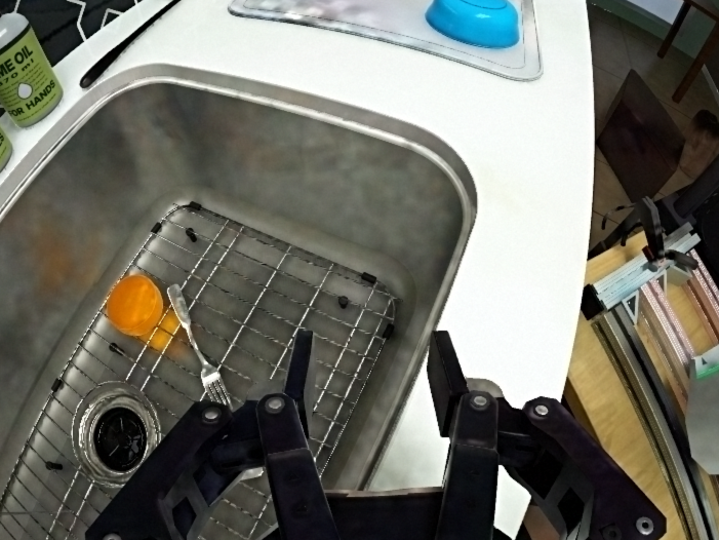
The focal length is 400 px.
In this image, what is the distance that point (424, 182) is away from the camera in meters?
0.348

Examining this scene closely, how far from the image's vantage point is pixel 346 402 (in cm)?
42.7

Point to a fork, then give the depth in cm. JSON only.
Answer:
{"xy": [184, 318], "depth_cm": 44.1}

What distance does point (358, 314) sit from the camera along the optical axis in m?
0.479

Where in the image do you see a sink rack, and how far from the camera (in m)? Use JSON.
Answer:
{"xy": [364, 276], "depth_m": 0.483}

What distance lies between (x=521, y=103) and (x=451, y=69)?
77 mm

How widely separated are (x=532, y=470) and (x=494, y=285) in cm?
14.8

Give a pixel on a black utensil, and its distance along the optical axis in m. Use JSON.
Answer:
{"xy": [105, 60], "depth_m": 0.343}

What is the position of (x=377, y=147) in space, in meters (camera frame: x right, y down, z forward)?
(0.017, -0.110, 0.343)

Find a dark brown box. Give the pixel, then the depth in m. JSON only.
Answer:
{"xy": [629, 123], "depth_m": 1.389}

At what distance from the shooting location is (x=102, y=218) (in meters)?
0.426

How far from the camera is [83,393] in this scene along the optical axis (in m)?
0.420

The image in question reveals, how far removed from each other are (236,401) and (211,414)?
0.363 metres

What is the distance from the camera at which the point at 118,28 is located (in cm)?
40.6

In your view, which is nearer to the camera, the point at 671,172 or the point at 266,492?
the point at 266,492

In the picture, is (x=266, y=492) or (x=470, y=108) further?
(x=266, y=492)

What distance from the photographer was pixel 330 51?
0.358 metres

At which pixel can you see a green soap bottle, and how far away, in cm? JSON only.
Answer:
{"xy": [36, 80], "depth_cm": 28.0}

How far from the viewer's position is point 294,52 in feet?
1.168

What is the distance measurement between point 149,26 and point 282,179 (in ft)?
0.934

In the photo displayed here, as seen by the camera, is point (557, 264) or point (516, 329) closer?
point (516, 329)

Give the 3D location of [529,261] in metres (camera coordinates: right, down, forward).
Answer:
(0.115, -0.006, 0.251)

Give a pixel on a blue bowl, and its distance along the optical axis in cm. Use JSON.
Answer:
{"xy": [484, 27], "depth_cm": 35.5}
